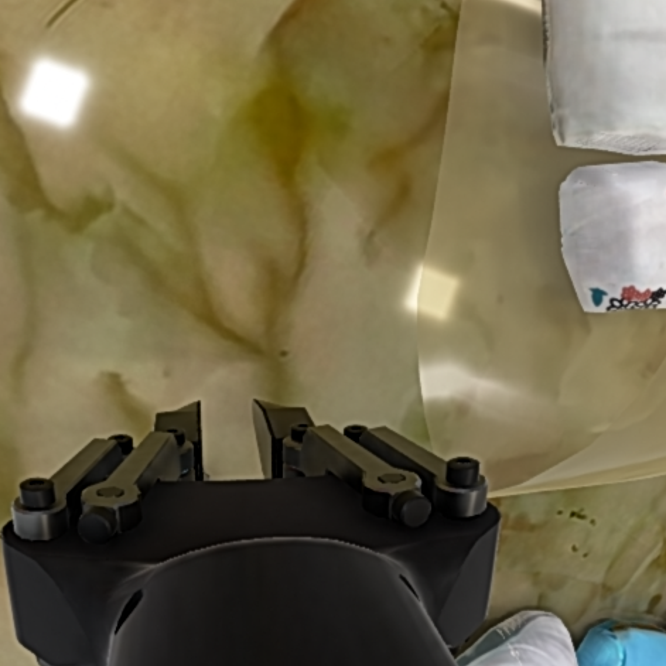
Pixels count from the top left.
depth of the rolled white shirt at (625, 81)
Answer in millimeters. Just the number.
231
depth of the surface at (24, 85)
Answer in millimeters. Just the number.
237
What's the distance to the surface at (283, 301) from the camera position in millimeters? Just the number.
280
Estimate the distance between the camera and the surface at (150, 150). Answer in millimeters. Just the number.
254
Can you measure the rolled white shirt at (625, 81) to the surface at (111, 20) in millimeters? Just the number.
209
Estimate depth: the surface at (267, 44). Answer in millimeters. Just the number.
254
How distant is the surface at (150, 150) from the surface at (286, 81) in millimeters? Just the number.
63
